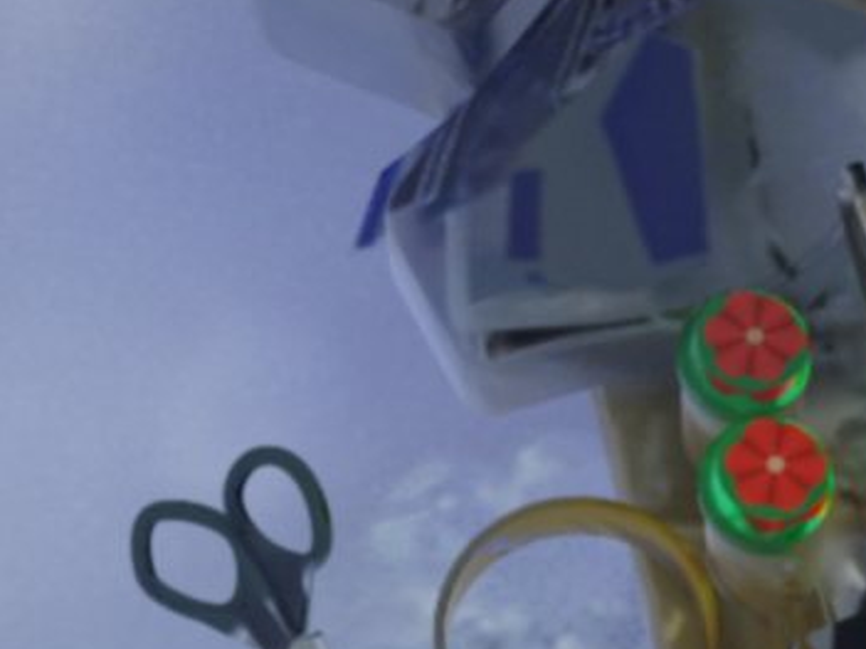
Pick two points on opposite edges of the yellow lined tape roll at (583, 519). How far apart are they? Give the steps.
Physical size ≈ 8.4 cm
Edges: (434, 644), (719, 644)
Apparent size = 719 − 434 = 285 px
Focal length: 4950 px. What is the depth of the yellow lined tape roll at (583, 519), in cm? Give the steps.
Distance = focal length × physical size ÷ apparent size = 4950 × 8.4 ÷ 285 = 145.9 cm
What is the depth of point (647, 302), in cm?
147.1
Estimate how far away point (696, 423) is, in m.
1.459
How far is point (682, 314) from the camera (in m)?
1.477
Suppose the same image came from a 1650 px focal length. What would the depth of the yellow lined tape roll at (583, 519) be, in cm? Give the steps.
Distance = focal length × physical size ÷ apparent size = 1650 × 8.4 ÷ 285 = 48.6 cm
